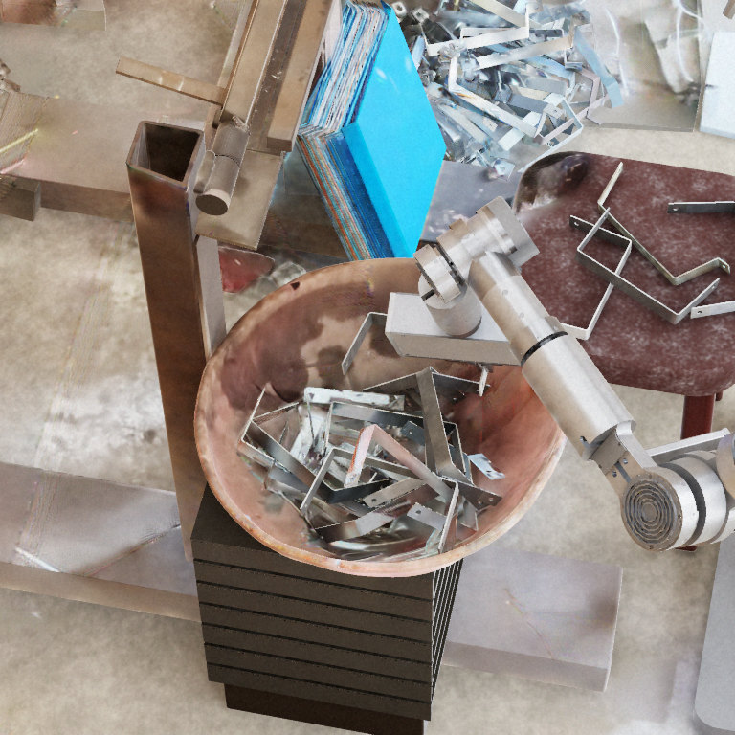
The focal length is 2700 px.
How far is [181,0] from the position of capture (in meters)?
3.89

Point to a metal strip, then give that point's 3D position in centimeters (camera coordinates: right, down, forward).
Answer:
[347, 360], at (-2.1, -0.8, 287.2)

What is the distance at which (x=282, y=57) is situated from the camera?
284.5 centimetres

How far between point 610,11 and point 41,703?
132.1cm

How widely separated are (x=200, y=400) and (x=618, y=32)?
1.22 m

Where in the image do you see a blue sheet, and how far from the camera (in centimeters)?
(412, 152), 351.2 centimeters

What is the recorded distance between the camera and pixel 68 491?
332.6cm

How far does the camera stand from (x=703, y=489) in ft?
7.95

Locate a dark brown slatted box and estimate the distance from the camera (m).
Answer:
[339, 616], 2.979 m

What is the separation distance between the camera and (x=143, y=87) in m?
3.79

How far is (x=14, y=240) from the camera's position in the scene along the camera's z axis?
3.64 m

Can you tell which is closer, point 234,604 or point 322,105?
point 234,604

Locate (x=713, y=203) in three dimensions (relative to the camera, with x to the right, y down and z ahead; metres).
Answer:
(0.399, -0.189, 3.118)

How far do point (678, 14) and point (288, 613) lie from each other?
1.27m

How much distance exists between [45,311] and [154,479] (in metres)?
0.31

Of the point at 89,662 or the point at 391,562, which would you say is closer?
the point at 391,562

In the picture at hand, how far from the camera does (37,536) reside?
3286 millimetres

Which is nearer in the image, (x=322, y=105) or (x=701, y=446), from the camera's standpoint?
(x=701, y=446)

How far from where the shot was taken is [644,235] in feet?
10.22

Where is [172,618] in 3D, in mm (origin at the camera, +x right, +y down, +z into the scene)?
(-238, 306, 3298)
